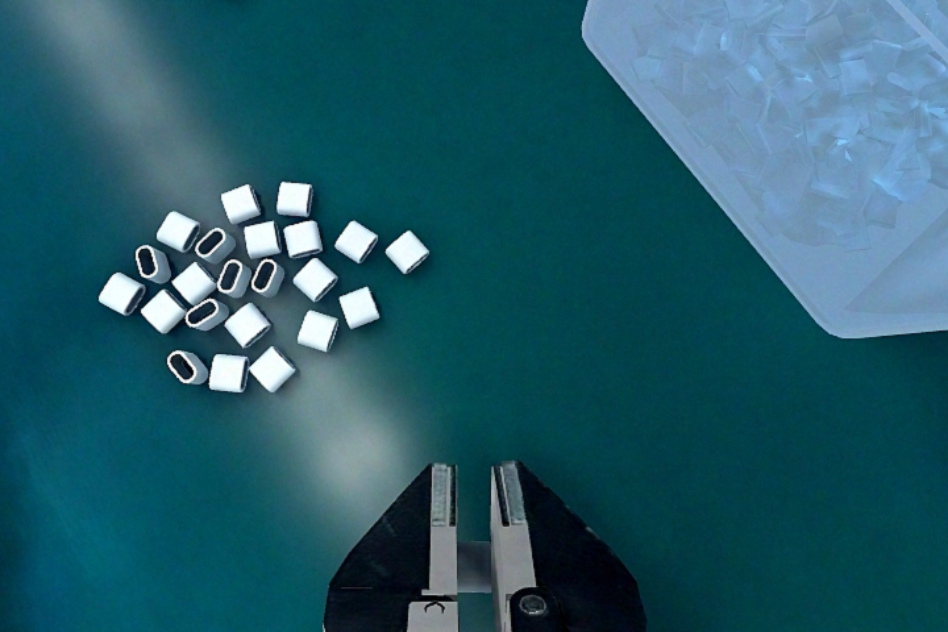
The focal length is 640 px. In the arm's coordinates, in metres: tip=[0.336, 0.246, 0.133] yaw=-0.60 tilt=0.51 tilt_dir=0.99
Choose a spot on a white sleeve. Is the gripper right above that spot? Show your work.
White sleeve: at (225, 285)
Spot straight below the gripper: (468, 494)
Error right in the picture: about -0.075 m
Error up in the picture: about 0.062 m
Picture right, in the arm's axes = (cos(yaw), sin(yaw)) = (cos(-0.60), sin(-0.60)) = (0.825, -0.565)
Picture up, in the arm's axes = (-sin(yaw), cos(yaw)) = (0.565, 0.825)
Move = error right * picture right + error up * picture up = -0.075 * (0.825, -0.565) + 0.062 * (0.565, 0.825) = (-0.027, 0.094) m
Target = tip + move = (0.336, 0.246) + (-0.027, 0.094) = (0.309, 0.340) m
Length of the move = sqrt((-0.027)^2 + 0.094^2) = 0.098 m
Lined up (within 0.02 m)? 0.098 >= 0.02, so no
